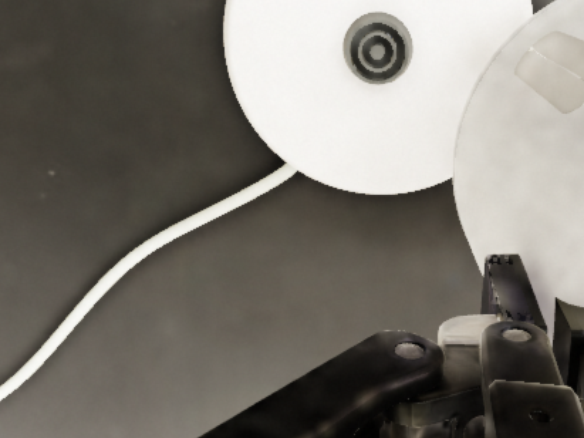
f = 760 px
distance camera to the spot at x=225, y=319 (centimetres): 39.5
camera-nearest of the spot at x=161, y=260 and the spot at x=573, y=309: spot at x=573, y=309
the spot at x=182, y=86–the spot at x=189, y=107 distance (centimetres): 1.0
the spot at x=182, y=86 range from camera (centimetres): 35.6
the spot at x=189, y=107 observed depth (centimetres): 35.9
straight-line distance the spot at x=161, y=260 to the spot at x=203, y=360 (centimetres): 6.0
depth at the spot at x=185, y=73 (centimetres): 35.4
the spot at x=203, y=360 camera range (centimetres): 40.6
